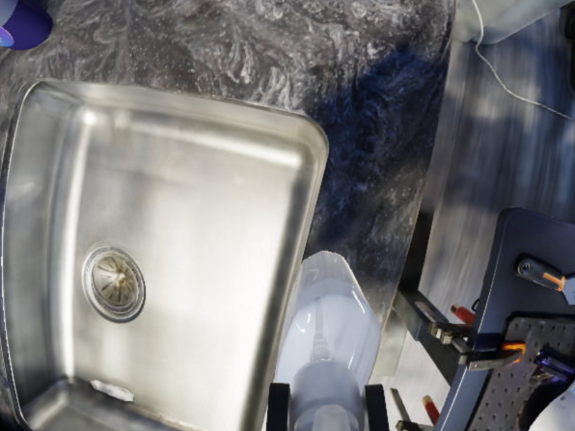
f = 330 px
Approach-axis distance from fingertips to the dish soap bottle located at (35, 25), please.

Around 0.246 metres

How far away is the translucent plastic bottle located at (336, 297) from the hand's fingertips?

Around 0.038 metres

Give the lateral move that would center the gripper on the dish soap bottle located at (35, 25).

Left by 0.313 metres

